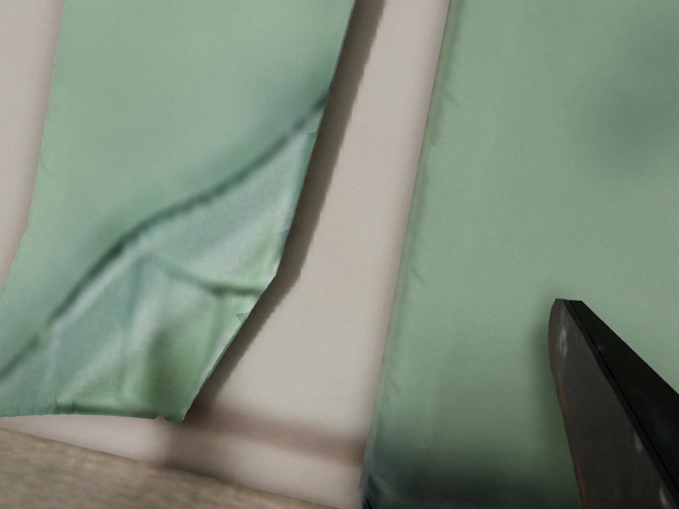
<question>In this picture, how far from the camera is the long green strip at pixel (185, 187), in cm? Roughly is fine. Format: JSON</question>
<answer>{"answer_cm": 15}</answer>
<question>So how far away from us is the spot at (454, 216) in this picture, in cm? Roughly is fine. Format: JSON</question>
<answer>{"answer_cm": 16}</answer>
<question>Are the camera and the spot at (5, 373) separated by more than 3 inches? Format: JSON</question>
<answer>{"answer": true}</answer>
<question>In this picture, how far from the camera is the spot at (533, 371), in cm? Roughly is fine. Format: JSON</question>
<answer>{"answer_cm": 16}</answer>
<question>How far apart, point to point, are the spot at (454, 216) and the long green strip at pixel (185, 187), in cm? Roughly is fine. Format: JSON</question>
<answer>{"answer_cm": 5}</answer>
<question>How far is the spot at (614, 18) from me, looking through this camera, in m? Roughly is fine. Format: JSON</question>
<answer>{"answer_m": 0.15}</answer>
